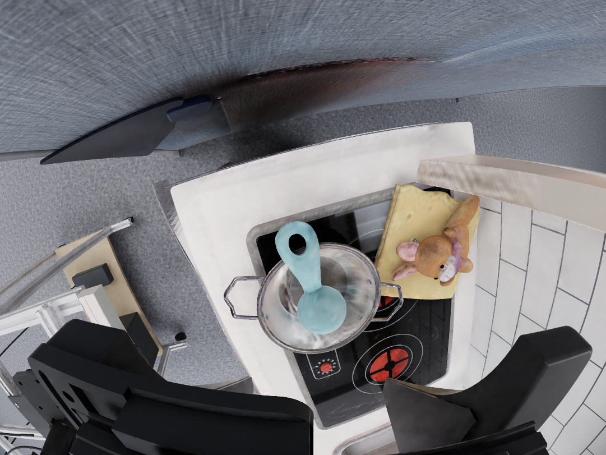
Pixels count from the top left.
How long would a straight line from the orange brown stuffed bunny at (447, 253) to the spot at (461, 431) be? No need to be exact.
18 cm
How long would a straight line from the spot at (47, 226) to the spot at (535, 198) be? No need to be exact.
118 cm
How long would a straight line from the spot at (179, 346) to the spot at (364, 361) be? No need to be exact.
79 cm
How long would a straight line from the spot at (435, 245) to the spot at (153, 26) be? No need to be exact.
25 cm
What's the difference between how far the spot at (179, 346) is and how far the orange brown stuffed bunny at (447, 253) is from the camera? No need to be exact.
62 cm
